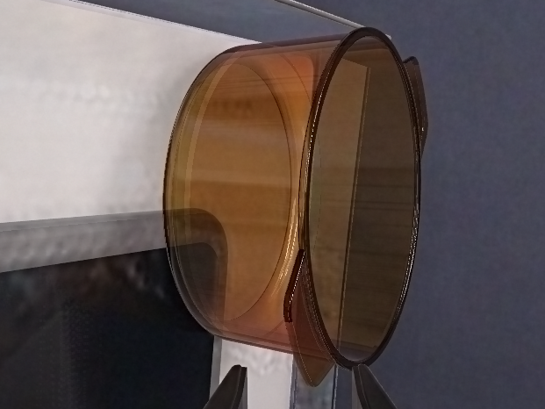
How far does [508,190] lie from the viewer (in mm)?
393

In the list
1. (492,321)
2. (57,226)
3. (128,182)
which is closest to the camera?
(57,226)

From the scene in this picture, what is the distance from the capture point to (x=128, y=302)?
0.19 meters

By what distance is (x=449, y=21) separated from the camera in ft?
1.31

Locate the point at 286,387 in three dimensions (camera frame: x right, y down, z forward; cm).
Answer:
(0.5, 5.9, 27.5)

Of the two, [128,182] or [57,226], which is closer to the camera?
[57,226]

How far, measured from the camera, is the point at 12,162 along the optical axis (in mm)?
163

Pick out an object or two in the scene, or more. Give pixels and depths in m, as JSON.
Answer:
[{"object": "amber clear pot", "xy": [275, 164], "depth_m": 0.178}]

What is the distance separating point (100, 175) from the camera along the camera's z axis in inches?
7.30

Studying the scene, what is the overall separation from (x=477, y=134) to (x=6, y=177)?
0.28m

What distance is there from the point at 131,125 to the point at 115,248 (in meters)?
0.03

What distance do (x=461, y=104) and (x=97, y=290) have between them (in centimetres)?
26.1

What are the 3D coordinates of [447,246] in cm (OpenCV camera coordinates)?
(8.5, 2.0, 40.8)

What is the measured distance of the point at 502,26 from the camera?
38.9 centimetres

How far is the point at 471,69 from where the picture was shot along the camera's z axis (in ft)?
1.30

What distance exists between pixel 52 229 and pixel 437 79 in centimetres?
27.4

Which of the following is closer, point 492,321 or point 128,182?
point 128,182

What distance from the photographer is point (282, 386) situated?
10.71 inches
